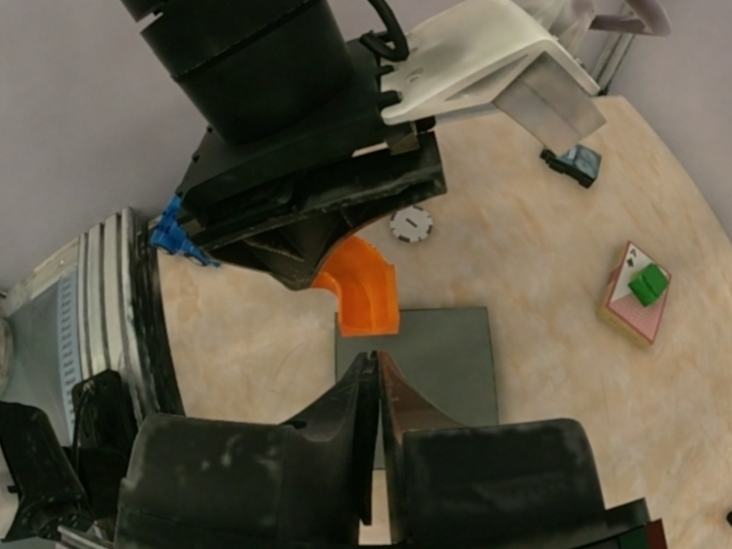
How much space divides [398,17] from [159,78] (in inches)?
9.48

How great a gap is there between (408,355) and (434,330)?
0.095ft

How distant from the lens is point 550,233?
31.7cm

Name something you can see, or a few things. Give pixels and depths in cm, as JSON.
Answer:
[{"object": "green block", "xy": [641, 286], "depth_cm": 25.1}]

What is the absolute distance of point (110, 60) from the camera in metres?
0.21

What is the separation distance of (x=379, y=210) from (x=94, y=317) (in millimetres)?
367

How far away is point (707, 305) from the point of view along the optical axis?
273 millimetres

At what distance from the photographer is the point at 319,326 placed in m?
0.29

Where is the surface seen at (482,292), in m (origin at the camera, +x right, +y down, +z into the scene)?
(0.103, 0.015, 0.296)

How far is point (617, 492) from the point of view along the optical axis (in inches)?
8.32

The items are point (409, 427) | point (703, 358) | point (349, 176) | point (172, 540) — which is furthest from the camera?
point (703, 358)

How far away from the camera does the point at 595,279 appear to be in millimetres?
295

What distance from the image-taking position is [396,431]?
0.07 meters

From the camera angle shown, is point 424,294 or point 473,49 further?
point 424,294

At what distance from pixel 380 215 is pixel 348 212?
0.039 ft

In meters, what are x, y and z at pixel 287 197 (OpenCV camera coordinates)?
(-0.026, -0.026, 0.113)

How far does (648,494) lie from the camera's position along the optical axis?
8.04 inches

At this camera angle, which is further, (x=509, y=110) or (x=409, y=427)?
(x=509, y=110)
